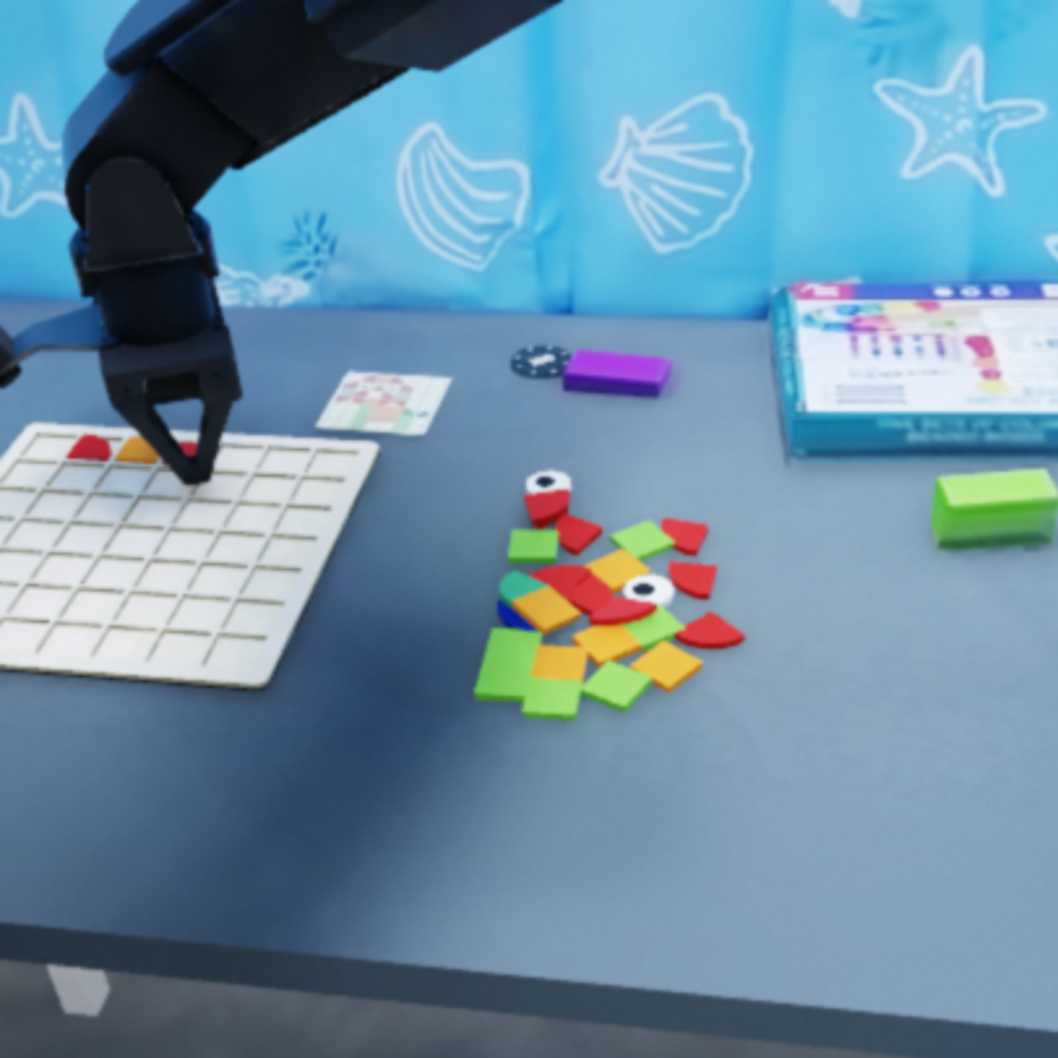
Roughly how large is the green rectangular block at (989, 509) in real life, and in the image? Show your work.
Actual size ≈ 6.4 cm
Opposite edges: (930, 514), (1057, 505)
Size in the image = sqrt((1057 - 930)^2 + (514 - 505)^2) = 127 px
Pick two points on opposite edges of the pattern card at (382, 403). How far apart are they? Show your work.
Actual size ≈ 6.6 cm
Opposite edges: (331, 401), (437, 407)
Size in the image = sqrt((437 - 331)^2 + (407 - 401)^2) = 106 px
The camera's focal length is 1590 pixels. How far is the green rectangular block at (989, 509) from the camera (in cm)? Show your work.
Distance from the camera = focal length * actual size / size in the image = 1590 * 6.4 / 127 = 80.1 cm
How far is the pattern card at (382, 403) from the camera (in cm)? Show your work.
Distance from the camera = focal length * actual size / size in the image = 1590 * 6.6 / 106 = 99.0 cm
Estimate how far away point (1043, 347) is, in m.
0.942
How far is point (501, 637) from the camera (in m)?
0.784
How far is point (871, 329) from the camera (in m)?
0.966
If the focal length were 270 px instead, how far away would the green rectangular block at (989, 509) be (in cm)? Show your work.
Distance from the camera = focal length * actual size / size in the image = 270 * 6.4 / 127 = 13.6 cm
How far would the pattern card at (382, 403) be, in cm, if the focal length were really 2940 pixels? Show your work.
Distance from the camera = focal length * actual size / size in the image = 2940 * 6.6 / 106 = 183.1 cm
